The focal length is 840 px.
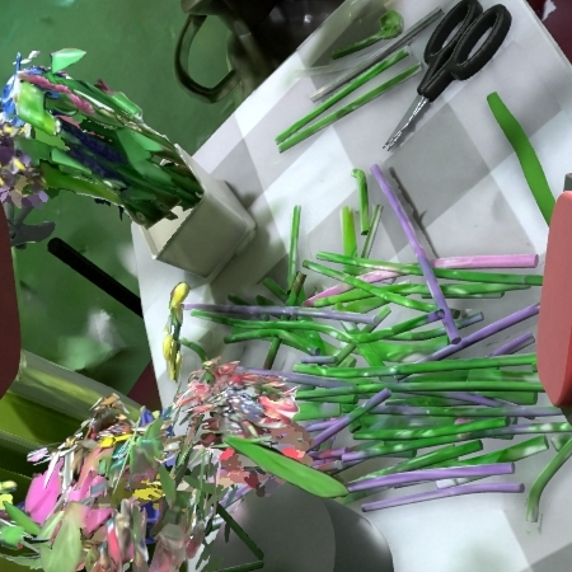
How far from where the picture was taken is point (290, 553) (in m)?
0.447

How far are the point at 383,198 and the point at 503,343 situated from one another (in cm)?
17.0

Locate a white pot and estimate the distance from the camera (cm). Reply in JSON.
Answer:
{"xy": [186, 215], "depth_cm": 70.8}

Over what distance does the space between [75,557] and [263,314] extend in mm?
302

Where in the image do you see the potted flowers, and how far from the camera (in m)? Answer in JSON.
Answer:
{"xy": [270, 554], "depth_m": 0.455}

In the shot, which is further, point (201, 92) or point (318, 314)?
point (201, 92)

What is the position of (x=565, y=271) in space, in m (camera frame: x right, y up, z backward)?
(0.046, 0.002, -0.141)

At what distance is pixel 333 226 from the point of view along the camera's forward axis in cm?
64.7

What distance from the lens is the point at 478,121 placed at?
59.1cm

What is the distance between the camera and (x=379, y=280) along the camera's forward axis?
574 mm

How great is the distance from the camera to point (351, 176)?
65.9cm

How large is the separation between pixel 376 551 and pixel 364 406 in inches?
3.54

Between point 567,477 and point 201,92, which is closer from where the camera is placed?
point 567,477

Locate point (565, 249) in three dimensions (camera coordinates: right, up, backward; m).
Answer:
(0.046, 0.005, -0.142)

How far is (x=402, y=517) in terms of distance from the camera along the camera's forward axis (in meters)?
0.485

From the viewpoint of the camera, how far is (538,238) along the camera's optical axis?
51.3 centimetres

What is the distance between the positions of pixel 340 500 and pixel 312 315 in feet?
0.442

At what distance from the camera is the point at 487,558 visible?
1.432 feet
